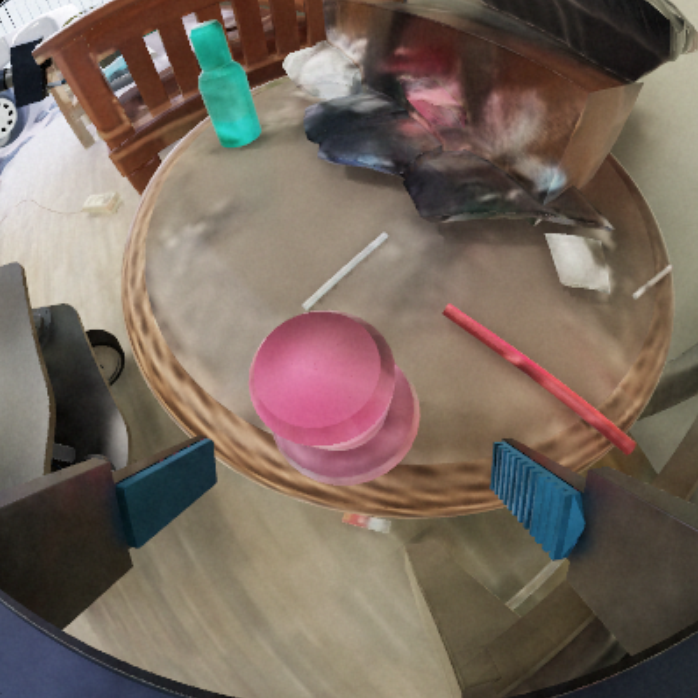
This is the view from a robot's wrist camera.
- closer to camera (the spot at column 402, row 512 vs the spot at column 102, row 341): The spot at column 402, row 512
- distance from the thin red rod at column 588, row 413 to the spot at column 304, row 327: 18 cm
- farther object (the small white wrapper at column 586, row 255 | the brown open box at column 509, row 90): The small white wrapper
